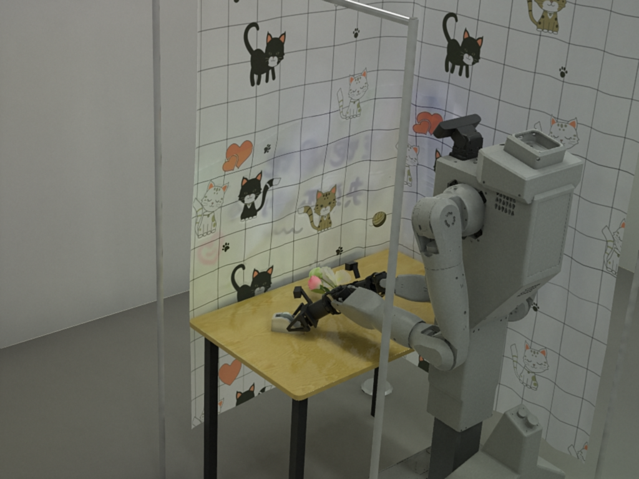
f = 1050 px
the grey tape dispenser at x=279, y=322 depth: 3.49 m
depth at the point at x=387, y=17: 2.45 m
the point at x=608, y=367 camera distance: 4.86 m
